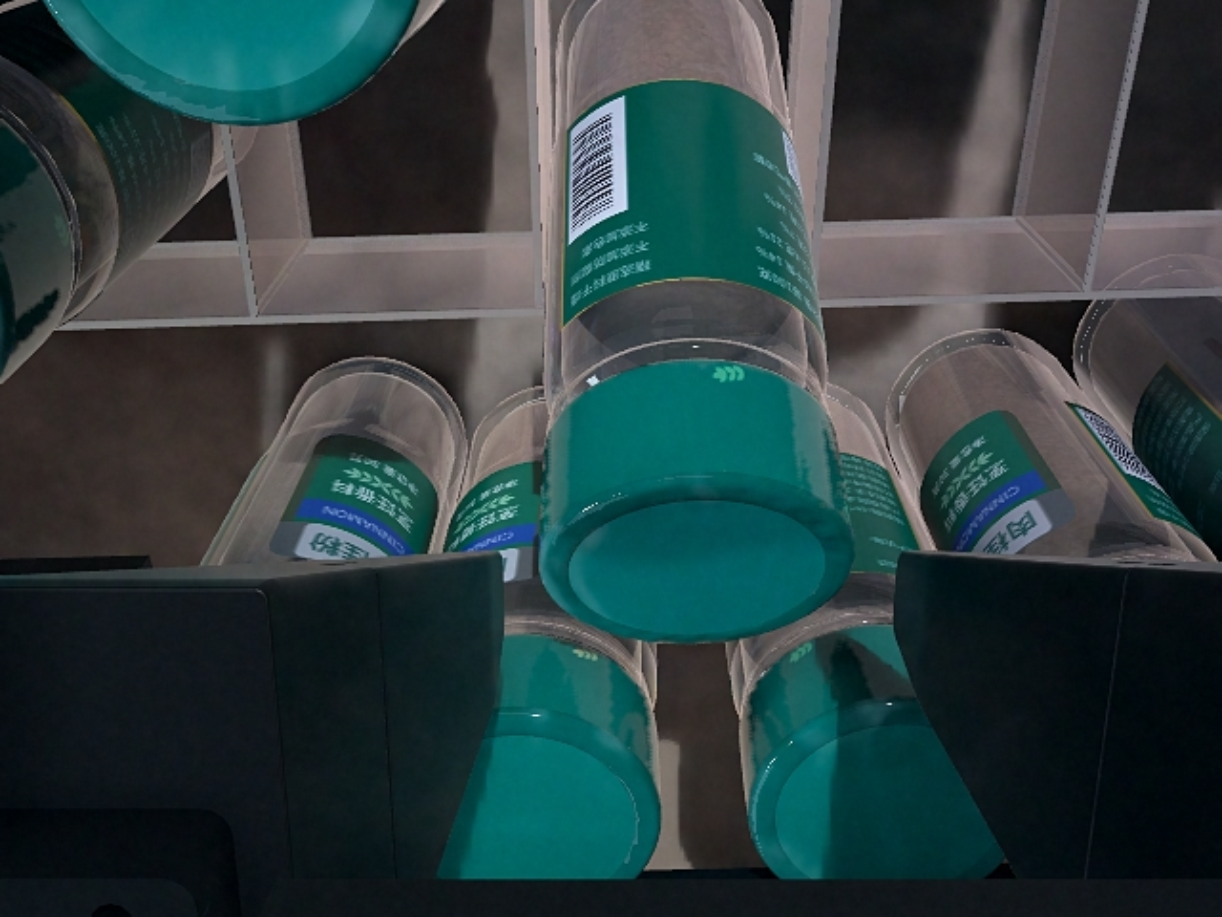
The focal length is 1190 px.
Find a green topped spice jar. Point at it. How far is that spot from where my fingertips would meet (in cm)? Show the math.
Where the fingertips would meet: pixel (699, 582), depth ≈ 14.6 cm
Green topped spice jar: pixel (694, 289), depth ≈ 15.9 cm
Ahead = object depth − fingertip depth = 15.9 − 14.6 = 1.3 cm
Right of the fingertips ≈ 0.0 cm
Down from the fingertips ≈ -3.8 cm
Total distance = √(ahead² + right² + down²) = √(1.3² + 0.0² + (-3.8)²) = 4.0 cm
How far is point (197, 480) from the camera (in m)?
0.284
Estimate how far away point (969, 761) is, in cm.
12.1
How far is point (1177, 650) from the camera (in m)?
0.085
